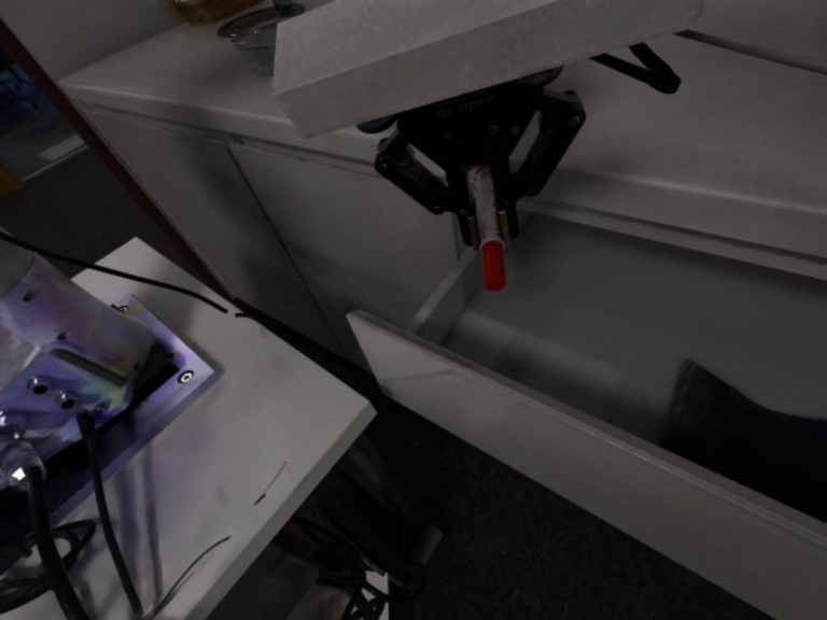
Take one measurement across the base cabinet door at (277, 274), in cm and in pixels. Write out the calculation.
Physical span ≈ 74.4 cm
Edge pixels: (153, 124), (348, 360)
Span in the image = √((348 - 153)² + (360 - 124)²) = 306 px
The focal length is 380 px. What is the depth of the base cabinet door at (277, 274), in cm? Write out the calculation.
Depth = focal length · physical span / span in the image = 380 · 74.4 / 306 = 92.4 cm
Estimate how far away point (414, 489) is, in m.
1.045
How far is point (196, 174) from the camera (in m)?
0.819
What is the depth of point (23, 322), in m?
0.343
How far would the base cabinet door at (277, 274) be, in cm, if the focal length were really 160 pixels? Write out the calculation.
Depth = focal length · physical span / span in the image = 160 · 74.4 / 306 = 38.9 cm
